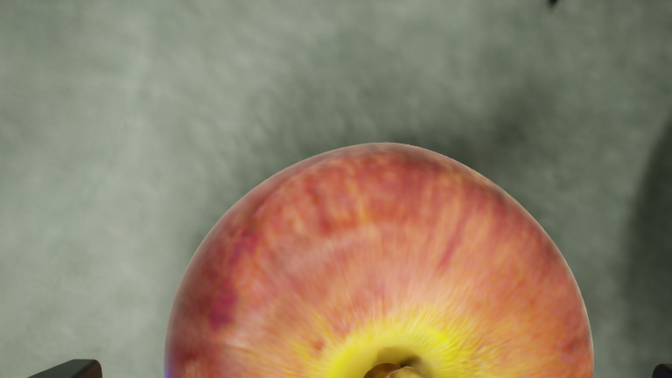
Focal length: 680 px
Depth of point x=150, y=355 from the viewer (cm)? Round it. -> About 16 centimeters
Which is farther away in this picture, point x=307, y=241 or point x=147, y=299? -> Point x=147, y=299
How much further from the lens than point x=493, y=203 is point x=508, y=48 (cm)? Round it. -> About 6 centimeters
